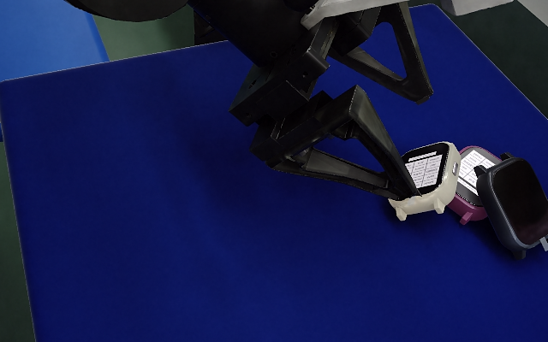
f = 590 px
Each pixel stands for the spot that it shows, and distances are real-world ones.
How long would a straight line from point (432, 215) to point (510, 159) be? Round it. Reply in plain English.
It comes to 2 inches.
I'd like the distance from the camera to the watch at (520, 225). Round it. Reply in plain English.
13 inches or so.
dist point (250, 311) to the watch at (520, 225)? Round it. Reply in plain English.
Roughly 6 inches in a straight line.
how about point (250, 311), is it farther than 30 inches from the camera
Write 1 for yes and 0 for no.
0
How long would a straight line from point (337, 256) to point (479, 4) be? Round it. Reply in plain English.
Just about 6 inches.
